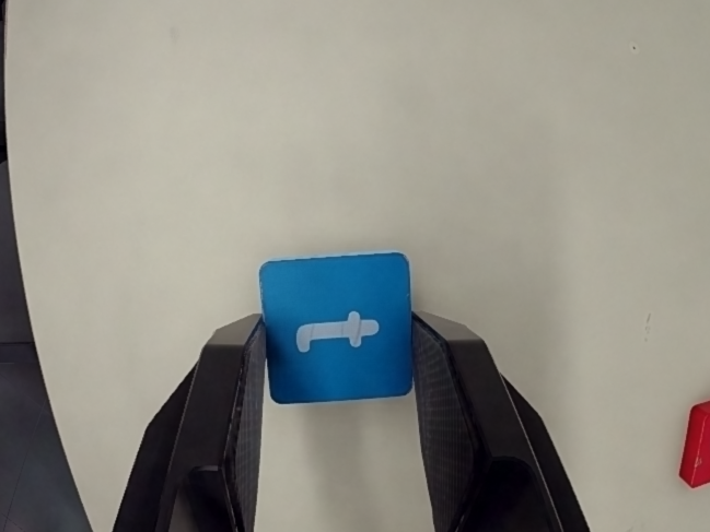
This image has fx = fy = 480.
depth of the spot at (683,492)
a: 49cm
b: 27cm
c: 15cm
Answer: c: 15cm
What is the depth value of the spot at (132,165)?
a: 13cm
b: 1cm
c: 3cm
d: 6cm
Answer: a: 13cm
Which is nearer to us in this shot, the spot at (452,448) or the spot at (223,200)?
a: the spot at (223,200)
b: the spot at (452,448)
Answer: b: the spot at (452,448)
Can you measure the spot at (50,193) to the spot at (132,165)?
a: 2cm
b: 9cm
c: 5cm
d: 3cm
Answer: d: 3cm
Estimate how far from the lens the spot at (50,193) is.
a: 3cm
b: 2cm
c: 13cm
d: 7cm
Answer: c: 13cm
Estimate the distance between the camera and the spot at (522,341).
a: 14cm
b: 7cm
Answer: a: 14cm
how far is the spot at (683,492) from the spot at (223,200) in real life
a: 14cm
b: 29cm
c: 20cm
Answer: c: 20cm
